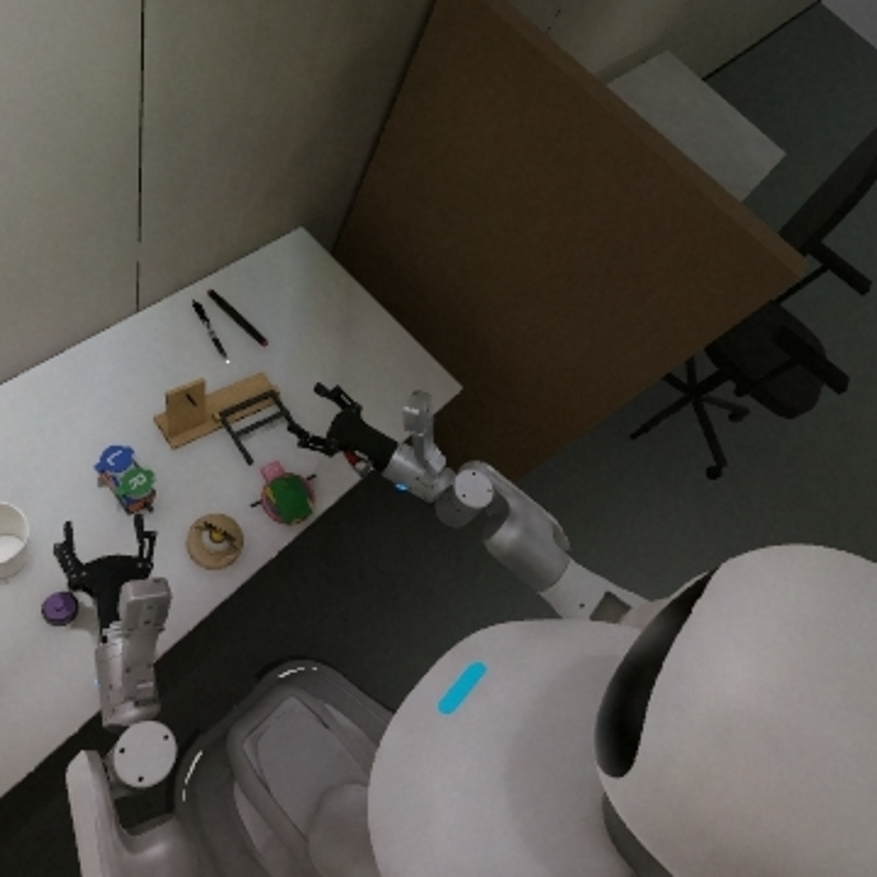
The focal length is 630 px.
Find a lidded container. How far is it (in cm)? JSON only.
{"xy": [118, 466], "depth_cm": 93.8}
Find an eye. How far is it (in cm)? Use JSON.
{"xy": [213, 554], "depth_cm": 97.0}
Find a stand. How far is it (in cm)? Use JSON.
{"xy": [225, 405], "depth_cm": 111.5}
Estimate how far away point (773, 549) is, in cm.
32.8
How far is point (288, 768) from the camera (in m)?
1.308
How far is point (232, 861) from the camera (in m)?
1.356
